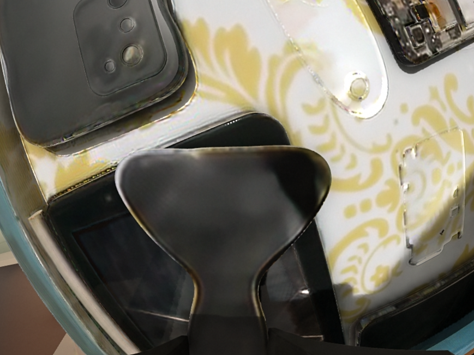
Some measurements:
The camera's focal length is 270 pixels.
**Question:** Is the whitish rod left or right of the gripper, and by how much, in centimeters? A rough figure will do.
**Answer:** Estimate: 7 centimeters left.

**Question:** Advance the TCP 3 centimeters along its approach direction: would it remain short of the whitish rod? Write 1 for yes and 0 for no.
**Answer:** 0

